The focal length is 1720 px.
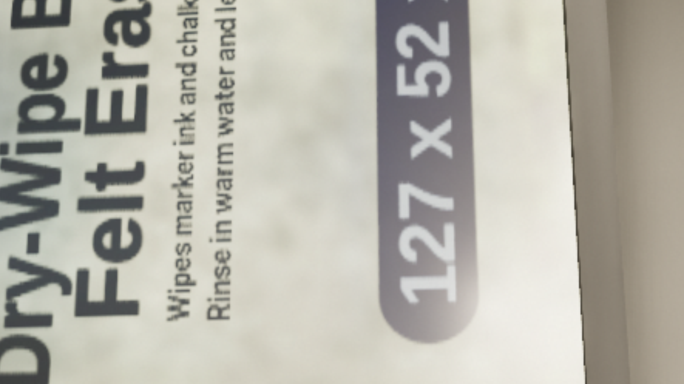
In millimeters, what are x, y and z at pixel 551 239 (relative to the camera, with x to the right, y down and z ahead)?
(15, 3, 125)

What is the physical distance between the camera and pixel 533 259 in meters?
0.124

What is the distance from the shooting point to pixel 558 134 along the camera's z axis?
0.419 feet

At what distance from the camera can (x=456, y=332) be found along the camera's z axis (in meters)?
0.122

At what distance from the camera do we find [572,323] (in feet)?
0.400

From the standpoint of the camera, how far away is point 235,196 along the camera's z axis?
0.128 m

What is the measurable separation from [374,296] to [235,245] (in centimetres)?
1.1

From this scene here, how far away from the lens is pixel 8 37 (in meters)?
0.135

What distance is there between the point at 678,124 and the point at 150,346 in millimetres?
59

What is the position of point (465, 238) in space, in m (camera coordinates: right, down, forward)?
(0.009, 0.003, 0.125)

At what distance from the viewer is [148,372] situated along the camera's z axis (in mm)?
123

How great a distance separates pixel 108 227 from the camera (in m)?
0.128

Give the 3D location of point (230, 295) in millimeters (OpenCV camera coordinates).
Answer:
(-8, 8, 125)

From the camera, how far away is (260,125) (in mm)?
130
